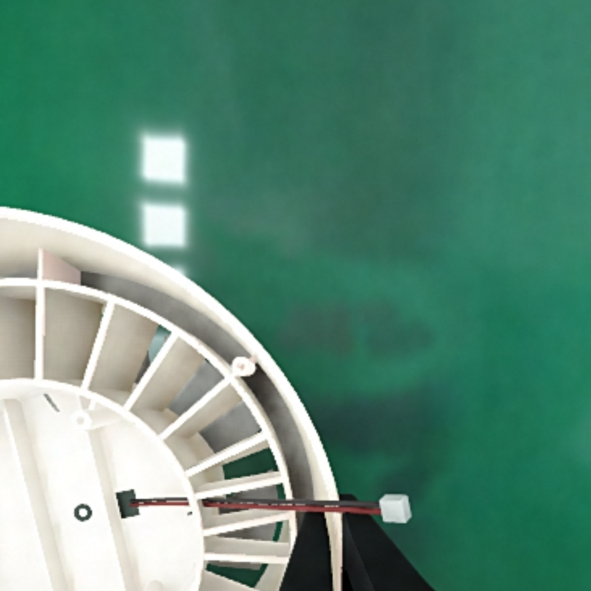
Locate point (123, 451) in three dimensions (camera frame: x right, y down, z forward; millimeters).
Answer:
(-50, 48, 108)

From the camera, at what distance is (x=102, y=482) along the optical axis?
0.331ft

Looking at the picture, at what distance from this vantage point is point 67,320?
0.101 m

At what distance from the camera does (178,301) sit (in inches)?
4.39

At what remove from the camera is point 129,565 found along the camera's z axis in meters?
0.100

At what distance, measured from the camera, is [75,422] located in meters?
0.090

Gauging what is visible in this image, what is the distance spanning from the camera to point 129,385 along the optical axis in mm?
106

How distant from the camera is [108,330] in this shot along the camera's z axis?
94 mm

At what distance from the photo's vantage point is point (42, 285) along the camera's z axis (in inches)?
3.67

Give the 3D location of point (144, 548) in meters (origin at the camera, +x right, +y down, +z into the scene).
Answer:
(-0.045, 0.076, 0.102)

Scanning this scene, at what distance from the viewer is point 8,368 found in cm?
9.5
